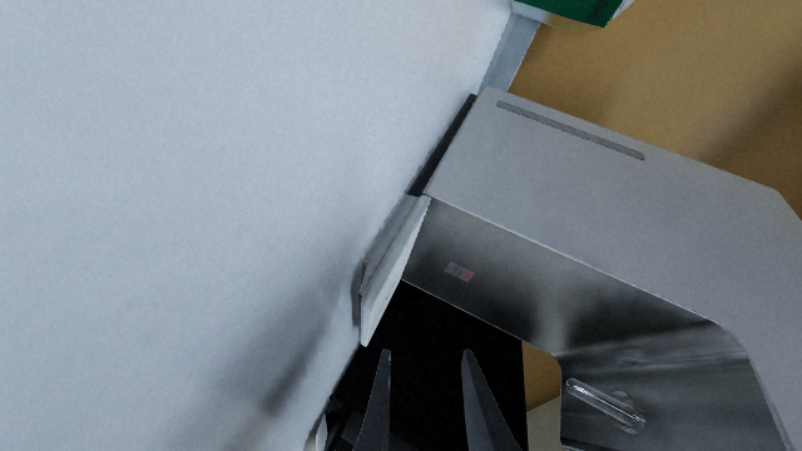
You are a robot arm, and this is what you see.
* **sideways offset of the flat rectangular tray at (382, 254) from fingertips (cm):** 2.3 to the left
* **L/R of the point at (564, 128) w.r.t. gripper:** right
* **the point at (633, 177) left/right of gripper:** right
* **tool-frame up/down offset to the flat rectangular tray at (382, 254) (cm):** 0.4 up
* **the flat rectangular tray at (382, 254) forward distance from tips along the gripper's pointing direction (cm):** 7.0
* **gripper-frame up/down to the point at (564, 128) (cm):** 6.7 up
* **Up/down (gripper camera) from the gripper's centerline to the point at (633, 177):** up
